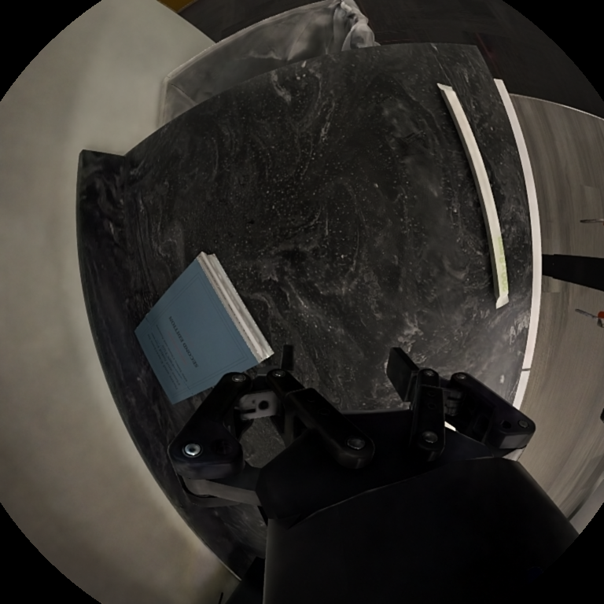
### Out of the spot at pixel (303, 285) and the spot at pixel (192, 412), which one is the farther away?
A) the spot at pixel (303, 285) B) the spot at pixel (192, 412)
B) the spot at pixel (192, 412)

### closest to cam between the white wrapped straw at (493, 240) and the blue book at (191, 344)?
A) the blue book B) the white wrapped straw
B) the white wrapped straw

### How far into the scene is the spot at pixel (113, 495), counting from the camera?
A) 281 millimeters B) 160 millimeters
A) 281 millimeters

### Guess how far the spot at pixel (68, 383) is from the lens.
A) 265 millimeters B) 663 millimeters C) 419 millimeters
A) 265 millimeters

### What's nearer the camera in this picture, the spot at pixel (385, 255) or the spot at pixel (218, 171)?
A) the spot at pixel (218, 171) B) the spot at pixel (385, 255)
B) the spot at pixel (385, 255)

